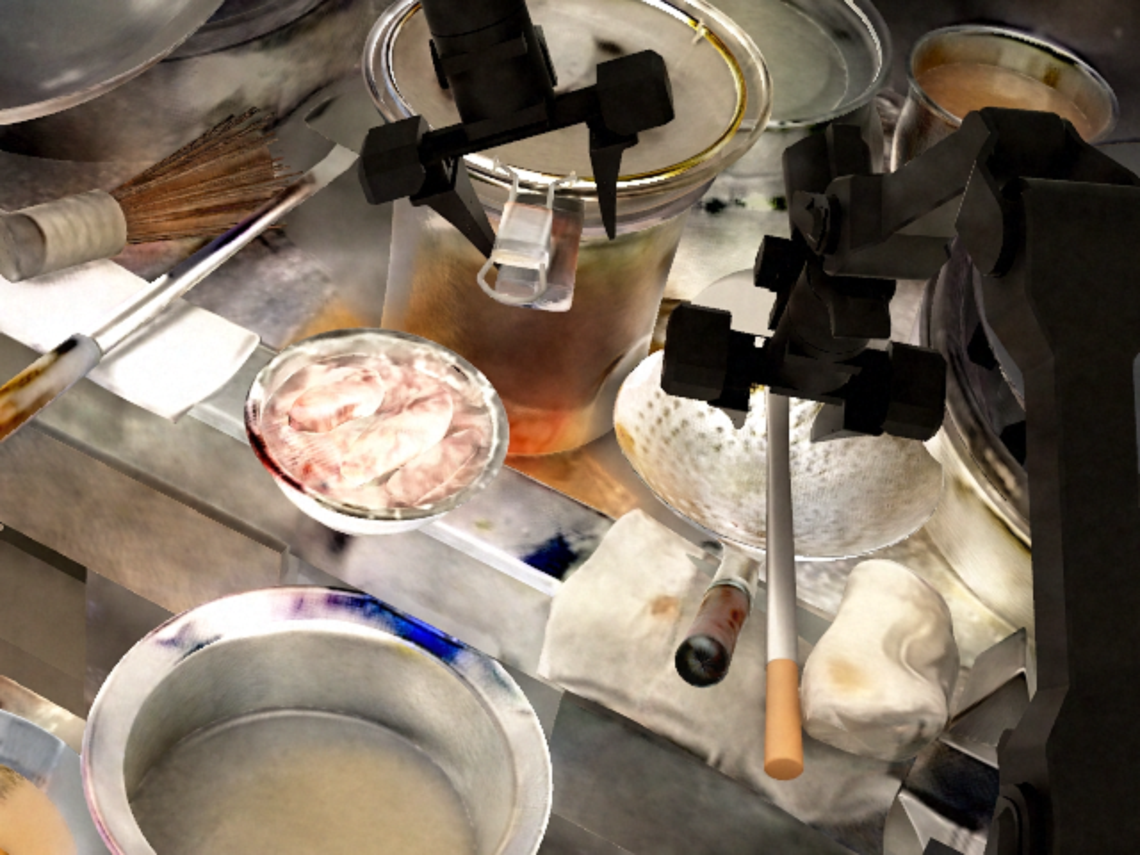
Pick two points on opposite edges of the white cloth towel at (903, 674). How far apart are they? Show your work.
True span ≈ 8.6 cm
Endpoints: (823, 634), (952, 698)
Span in the image = √((952 - 823)² + (698 - 634)²) = 144 px
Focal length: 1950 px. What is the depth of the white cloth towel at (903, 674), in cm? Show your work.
Distance from the camera = focal length · true span / span in the image = 1950 · 8.6 / 144 = 116.5 cm
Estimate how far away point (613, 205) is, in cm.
115.8
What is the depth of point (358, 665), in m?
1.345
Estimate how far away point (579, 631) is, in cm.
122.4
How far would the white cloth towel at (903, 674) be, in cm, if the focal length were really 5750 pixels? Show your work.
Distance from the camera = focal length · true span / span in the image = 5750 · 8.6 / 144 = 343.4 cm
